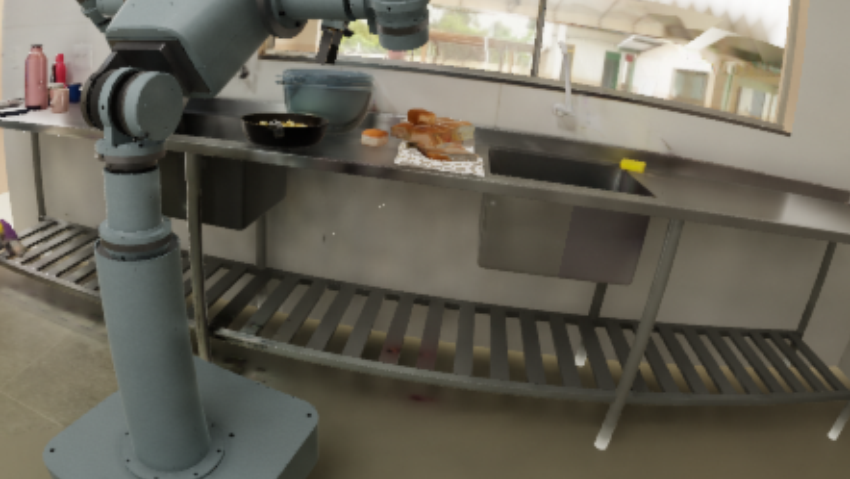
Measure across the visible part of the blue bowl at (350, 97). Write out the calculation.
Actual size ≈ 27.9 cm
Edge pixels: (284, 104), (366, 109)
Apparent size = √((366 - 284)² + (109 - 104)²) = 82 px
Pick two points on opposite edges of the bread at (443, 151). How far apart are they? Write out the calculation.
Actual size ≈ 15.5 cm
Edge pixels: (417, 151), (469, 151)
Apparent size = 469 - 417 = 52 px
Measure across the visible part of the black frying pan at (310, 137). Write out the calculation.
Actual size ≈ 24.8 cm
Edge pixels: (242, 129), (326, 129)
Apparent size = 326 - 242 = 84 px
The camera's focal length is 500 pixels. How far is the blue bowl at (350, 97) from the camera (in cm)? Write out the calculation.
Depth = focal length × actual size / apparent size = 500 × 27.9 / 82 = 170.1 cm
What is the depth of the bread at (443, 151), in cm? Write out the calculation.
Depth = focal length × actual size / apparent size = 500 × 15.5 / 52 = 149.0 cm
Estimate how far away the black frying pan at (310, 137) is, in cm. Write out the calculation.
Depth = focal length × actual size / apparent size = 500 × 24.8 / 84 = 147.6 cm
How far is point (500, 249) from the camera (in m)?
1.433
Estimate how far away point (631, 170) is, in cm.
166.6
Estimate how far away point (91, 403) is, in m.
1.350
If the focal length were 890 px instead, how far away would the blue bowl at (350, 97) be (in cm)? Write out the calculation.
Depth = focal length × actual size / apparent size = 890 × 27.9 / 82 = 302.8 cm
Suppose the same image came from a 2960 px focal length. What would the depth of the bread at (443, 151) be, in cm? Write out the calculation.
Depth = focal length × actual size / apparent size = 2960 × 15.5 / 52 = 882.3 cm
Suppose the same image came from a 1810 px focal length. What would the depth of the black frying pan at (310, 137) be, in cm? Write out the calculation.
Depth = focal length × actual size / apparent size = 1810 × 24.8 / 84 = 534.4 cm
